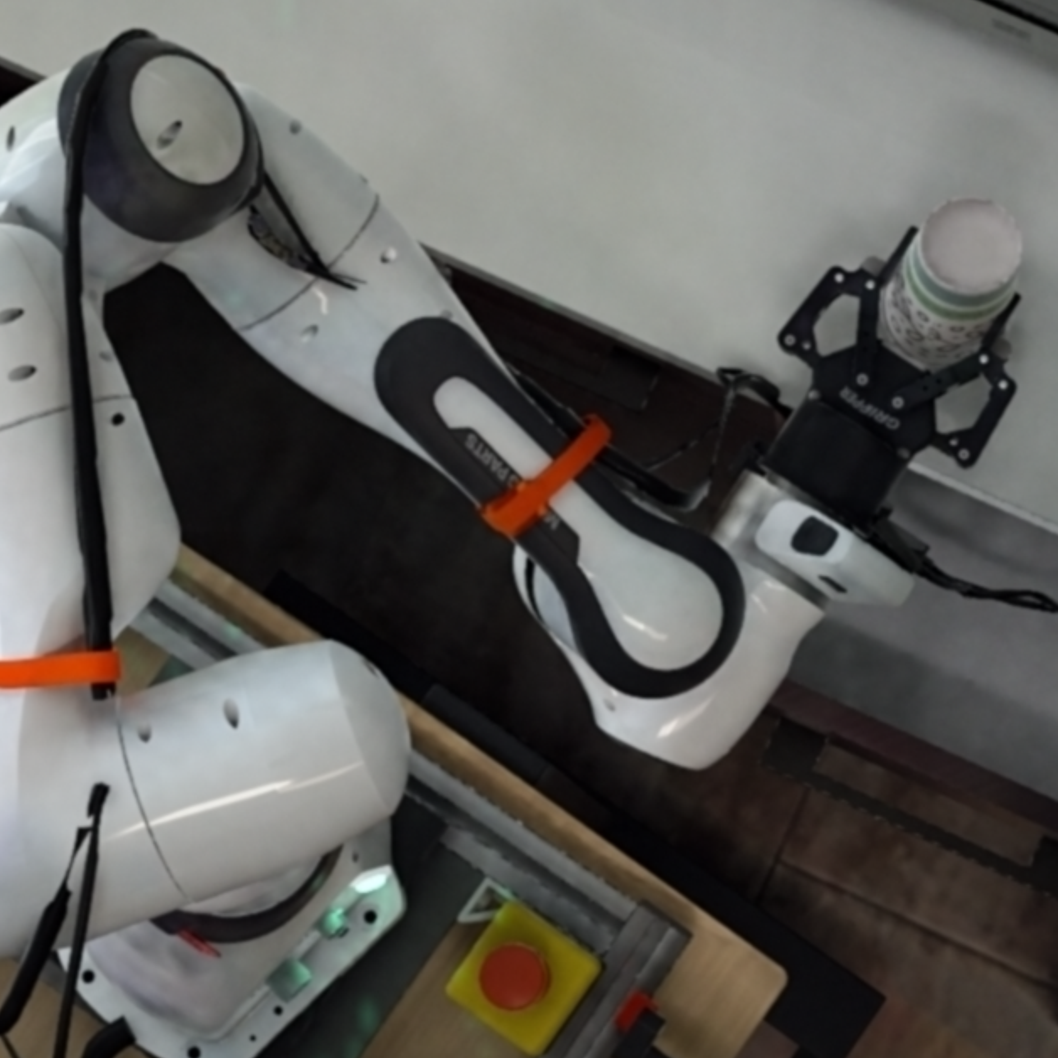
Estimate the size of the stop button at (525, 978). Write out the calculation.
Real span ≈ 7.6 cm
Edges: (476, 943), (575, 1014)
Apparent span = √((575 − 476)² + (1014 − 943)²) = 122 px
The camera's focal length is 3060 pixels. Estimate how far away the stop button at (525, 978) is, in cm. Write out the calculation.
Distance from the camera = focal length × real span / apparent span = 3060 × 7.6 / 122 = 190.6 cm
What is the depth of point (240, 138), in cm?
155.2
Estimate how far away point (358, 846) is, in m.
1.780
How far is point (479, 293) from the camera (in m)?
2.079
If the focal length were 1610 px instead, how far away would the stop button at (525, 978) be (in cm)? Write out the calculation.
Distance from the camera = focal length × real span / apparent span = 1610 × 7.6 / 122 = 100.3 cm
